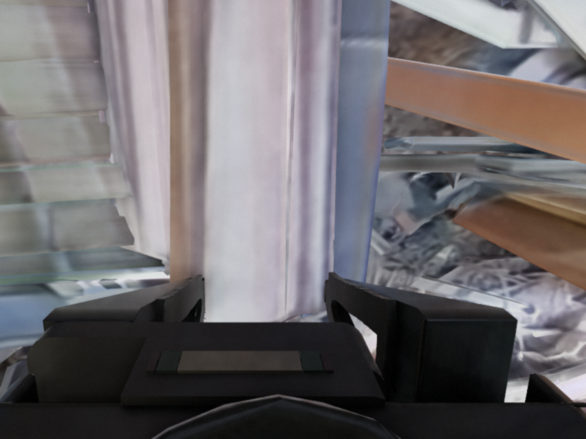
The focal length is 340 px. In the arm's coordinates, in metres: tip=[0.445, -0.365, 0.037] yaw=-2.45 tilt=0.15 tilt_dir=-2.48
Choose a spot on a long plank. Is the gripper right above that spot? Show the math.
Long plank: pixel (540, 164)
Going straight down, the gripper lands at: (263, 282)
Gap right in the image ~ 0.279 m
Gap up in the image ~ 0.029 m
Image right, in the arm's axes = (cos(yaw), sin(yaw)) = (cos(-2.45), sin(-2.45)) = (-0.770, -0.638)
Image up, in the arm's axes = (-sin(yaw), cos(yaw)) = (0.638, -0.770)
Move = gap right * image right + gap up * image up = 0.279 * (-0.770, -0.638) + 0.029 * (0.638, -0.770) = (-0.196, -0.200) m
New position = tip + move = (0.445, -0.365) + (-0.196, -0.200) = (0.249, -0.565) m
Length of the move = sqrt((-0.196)**2 + (-0.200)**2) = 0.280 m
Lined up (within 0.02 m)? 0.280 >= 0.02, so no
